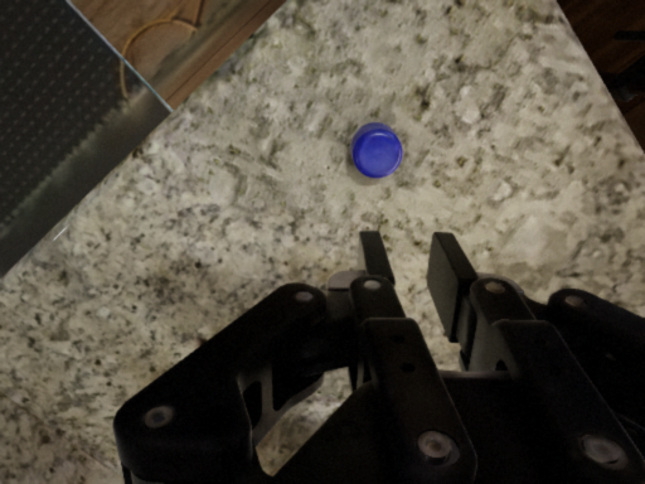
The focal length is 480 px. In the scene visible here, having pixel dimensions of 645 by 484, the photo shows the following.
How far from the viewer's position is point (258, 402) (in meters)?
0.106

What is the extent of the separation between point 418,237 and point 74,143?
1163 mm

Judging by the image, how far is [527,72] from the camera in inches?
11.22

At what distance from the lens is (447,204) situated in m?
0.319

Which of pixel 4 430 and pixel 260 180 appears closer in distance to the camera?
pixel 260 180

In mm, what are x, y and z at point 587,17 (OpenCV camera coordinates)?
(617, -523, 1106)

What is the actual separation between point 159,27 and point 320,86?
3.266 feet

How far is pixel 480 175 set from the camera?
31.1 centimetres

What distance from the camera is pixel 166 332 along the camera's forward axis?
1.177 ft

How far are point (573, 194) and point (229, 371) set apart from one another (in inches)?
11.64

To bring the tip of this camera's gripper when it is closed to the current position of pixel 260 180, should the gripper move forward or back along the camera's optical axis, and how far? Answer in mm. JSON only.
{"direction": "forward", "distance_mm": 140}

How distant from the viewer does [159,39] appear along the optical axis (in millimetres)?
1123

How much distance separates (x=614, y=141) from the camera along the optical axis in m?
0.302

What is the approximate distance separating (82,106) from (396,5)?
3.720ft

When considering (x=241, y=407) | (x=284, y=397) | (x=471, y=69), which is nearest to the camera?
(x=241, y=407)

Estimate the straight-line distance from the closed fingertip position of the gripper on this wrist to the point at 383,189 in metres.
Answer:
0.149

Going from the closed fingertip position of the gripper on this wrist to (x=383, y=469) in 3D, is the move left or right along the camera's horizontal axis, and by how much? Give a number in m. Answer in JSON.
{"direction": "left", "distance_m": 0.019}

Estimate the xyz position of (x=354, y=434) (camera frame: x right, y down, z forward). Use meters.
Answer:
(0.006, 0.034, 0.083)

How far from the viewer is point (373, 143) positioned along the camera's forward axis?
0.278 meters

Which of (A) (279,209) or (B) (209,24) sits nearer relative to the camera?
(A) (279,209)

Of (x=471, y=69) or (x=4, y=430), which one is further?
(x=4, y=430)

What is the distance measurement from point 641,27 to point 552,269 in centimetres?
110.5

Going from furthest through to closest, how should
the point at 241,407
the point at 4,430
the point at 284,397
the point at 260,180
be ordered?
the point at 4,430, the point at 260,180, the point at 284,397, the point at 241,407

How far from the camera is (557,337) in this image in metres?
0.099

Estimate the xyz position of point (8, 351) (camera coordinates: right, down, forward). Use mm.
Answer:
(-242, 84, 365)

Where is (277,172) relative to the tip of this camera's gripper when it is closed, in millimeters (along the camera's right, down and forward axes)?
(-58, -51, 138)

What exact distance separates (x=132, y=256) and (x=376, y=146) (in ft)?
0.608
